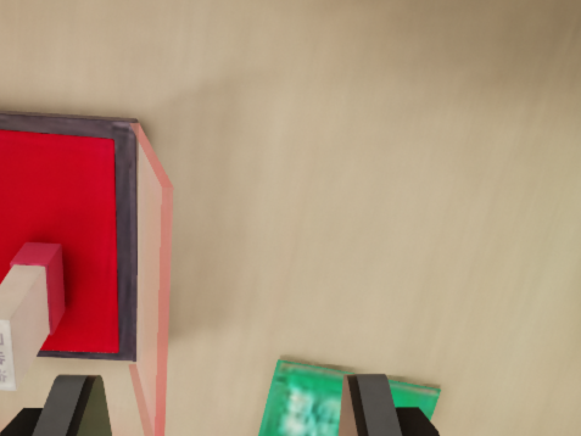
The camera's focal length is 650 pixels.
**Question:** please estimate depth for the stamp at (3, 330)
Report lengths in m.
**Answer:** Approximately 0.249 m.

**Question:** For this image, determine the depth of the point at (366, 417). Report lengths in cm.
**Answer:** It's about 10.2 cm away.

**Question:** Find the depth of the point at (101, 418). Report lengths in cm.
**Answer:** About 11.1 cm.

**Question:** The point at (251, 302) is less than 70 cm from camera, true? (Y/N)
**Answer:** Y.

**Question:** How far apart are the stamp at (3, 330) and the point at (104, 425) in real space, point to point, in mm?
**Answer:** Close to 157 mm.

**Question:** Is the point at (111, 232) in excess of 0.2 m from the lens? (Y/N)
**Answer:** Y.

